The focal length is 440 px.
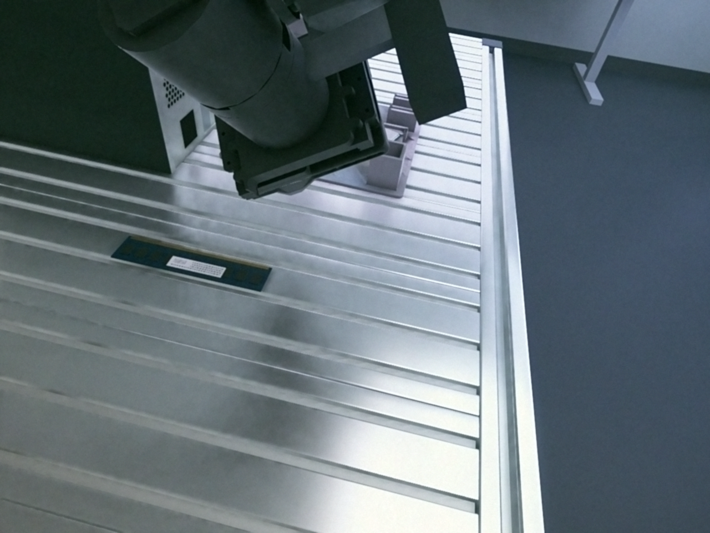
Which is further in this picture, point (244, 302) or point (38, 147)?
point (38, 147)

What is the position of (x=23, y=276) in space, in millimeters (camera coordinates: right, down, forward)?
(-265, 8, 354)

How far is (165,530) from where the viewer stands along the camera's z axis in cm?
24.2

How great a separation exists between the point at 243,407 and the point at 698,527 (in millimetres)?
1208

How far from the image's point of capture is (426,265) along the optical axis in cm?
41.9

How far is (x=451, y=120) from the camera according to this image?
63.0 cm

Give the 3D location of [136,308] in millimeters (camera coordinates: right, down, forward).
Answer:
(-172, 33, 349)

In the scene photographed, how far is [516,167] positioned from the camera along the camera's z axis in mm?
2034

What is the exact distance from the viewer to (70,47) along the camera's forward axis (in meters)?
0.393

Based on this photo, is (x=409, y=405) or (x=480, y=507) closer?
(x=480, y=507)

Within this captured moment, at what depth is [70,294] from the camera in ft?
1.154

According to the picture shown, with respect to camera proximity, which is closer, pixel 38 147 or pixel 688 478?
pixel 38 147

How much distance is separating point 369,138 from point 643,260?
5.793 feet

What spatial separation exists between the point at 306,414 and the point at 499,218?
31.8cm

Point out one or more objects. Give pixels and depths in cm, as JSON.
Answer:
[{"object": "memory module", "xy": [147, 255], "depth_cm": 38.0}]

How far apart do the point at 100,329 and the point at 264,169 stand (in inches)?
7.18

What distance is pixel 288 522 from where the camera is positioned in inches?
9.88

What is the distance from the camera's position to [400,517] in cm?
25.9
